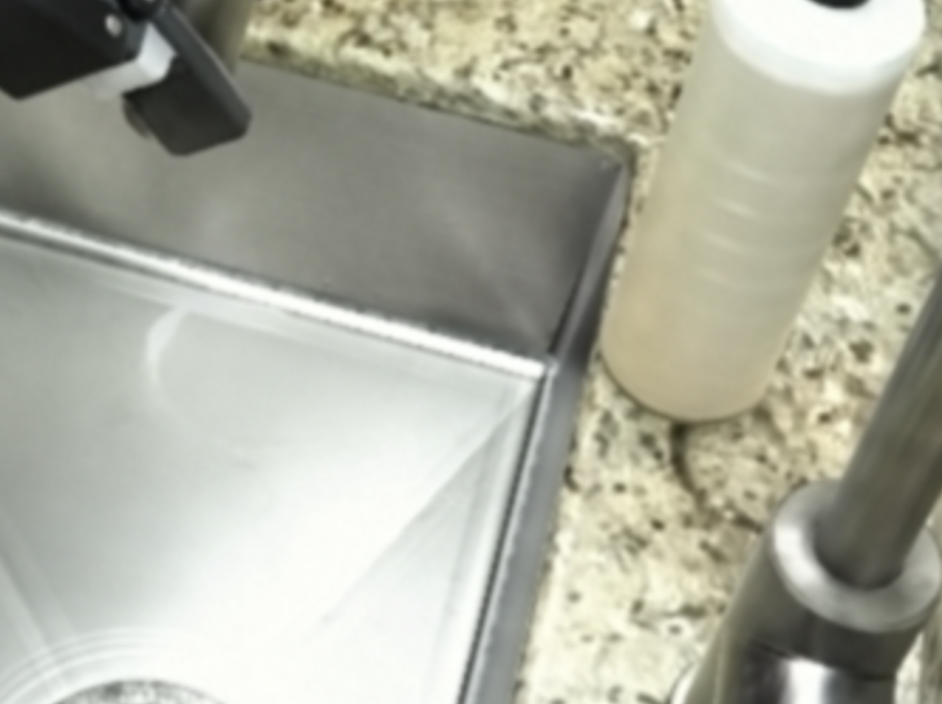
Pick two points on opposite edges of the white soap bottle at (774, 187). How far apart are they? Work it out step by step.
Physical size ≈ 5.9 cm
Opposite edges: (662, 151), (845, 211)
Size in pixels = √((845 − 662)² + (211 − 151)²) = 193 px
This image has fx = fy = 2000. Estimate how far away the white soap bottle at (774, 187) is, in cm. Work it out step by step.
Depth = focal length × physical size / size in pixels = 2000 × 5.9 / 193 = 61.1 cm
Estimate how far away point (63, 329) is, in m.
0.913
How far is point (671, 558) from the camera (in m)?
0.660
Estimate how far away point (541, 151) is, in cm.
82.3
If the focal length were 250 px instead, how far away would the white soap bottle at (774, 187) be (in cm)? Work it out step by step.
Depth = focal length × physical size / size in pixels = 250 × 5.9 / 193 = 7.6 cm
